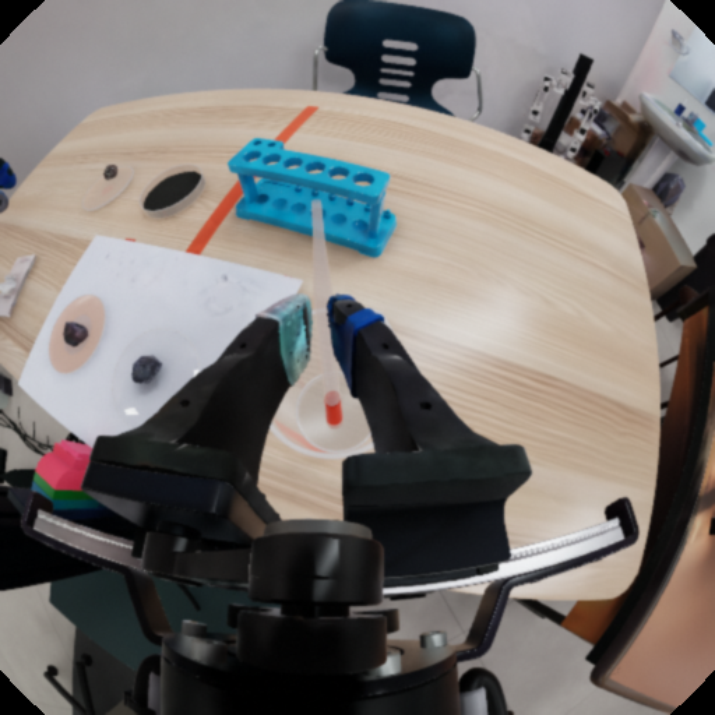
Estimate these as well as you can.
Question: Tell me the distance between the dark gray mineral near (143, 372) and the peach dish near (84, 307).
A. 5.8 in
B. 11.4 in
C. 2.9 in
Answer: A. 5.8 in

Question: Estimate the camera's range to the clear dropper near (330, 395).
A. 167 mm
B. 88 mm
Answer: A. 167 mm

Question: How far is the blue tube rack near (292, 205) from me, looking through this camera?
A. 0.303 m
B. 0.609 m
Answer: A. 0.303 m

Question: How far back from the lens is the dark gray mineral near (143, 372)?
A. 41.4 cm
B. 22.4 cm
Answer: B. 22.4 cm

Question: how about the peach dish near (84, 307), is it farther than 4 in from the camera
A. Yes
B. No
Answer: A. Yes

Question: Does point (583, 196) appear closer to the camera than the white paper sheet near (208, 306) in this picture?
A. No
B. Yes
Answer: A. No

